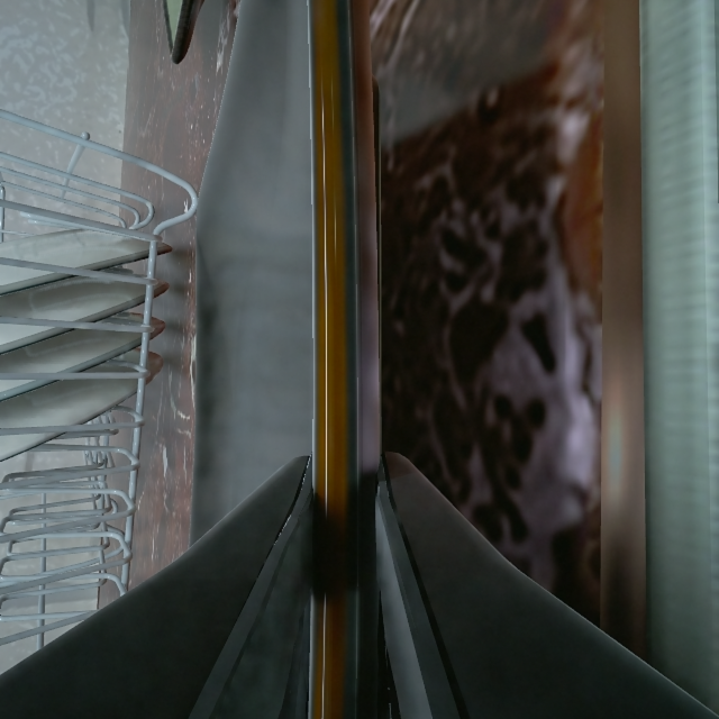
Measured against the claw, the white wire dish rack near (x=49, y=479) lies left.
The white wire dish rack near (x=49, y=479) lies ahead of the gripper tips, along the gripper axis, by 17 centimeters.
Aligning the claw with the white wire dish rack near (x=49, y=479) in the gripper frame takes 15 centimeters to the left and 12 centimeters down.
